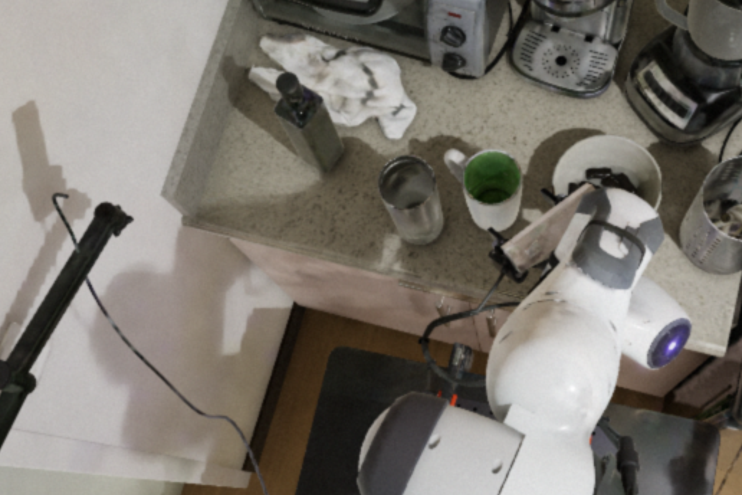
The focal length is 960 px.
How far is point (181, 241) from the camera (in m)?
1.55
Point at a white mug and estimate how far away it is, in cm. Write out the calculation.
Location: (489, 169)
Edge pixels: (464, 196), (520, 168)
Apparent size = √((520 − 464)² + (196 − 168)²) = 63 px
True size ≈ 8.7 cm
Distance from the camera = focal length × true size ÷ apparent size = 960 × 8.7 ÷ 63 = 132.6 cm
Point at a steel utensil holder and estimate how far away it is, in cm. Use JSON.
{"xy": [724, 176], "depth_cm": 133.1}
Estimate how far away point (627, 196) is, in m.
1.04
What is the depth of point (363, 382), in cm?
148.8
